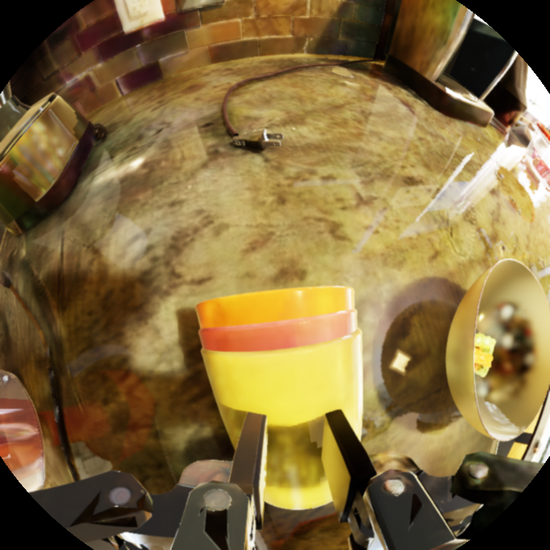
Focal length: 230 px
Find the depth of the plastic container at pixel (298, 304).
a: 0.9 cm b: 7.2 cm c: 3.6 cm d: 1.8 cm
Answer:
b: 7.2 cm
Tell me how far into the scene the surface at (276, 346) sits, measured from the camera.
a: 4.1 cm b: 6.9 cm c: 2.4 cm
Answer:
b: 6.9 cm
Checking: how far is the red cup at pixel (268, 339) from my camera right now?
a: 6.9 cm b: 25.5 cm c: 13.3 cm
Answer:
a: 6.9 cm
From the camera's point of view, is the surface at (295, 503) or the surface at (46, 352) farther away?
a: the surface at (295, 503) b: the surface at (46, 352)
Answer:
b: the surface at (46, 352)
